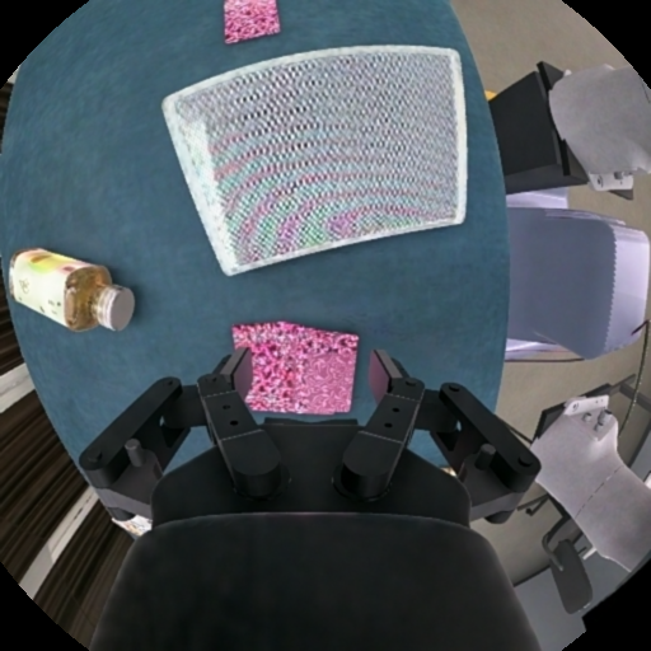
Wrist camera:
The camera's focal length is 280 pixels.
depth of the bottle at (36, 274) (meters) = 0.166
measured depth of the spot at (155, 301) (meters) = 0.243
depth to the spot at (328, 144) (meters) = 0.150
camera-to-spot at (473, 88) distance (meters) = 0.188
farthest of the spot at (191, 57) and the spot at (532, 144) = spot at (532, 144)
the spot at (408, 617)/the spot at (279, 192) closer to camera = spot at (408, 617)
